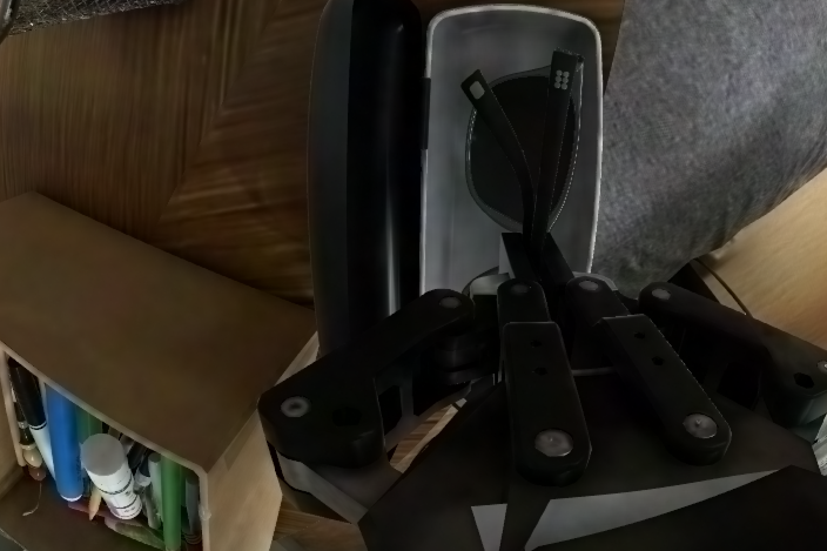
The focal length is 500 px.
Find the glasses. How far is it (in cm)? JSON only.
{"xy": [530, 201], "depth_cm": 15.2}
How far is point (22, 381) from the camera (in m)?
0.217
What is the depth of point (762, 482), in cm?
3.5
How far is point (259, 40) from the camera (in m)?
0.192
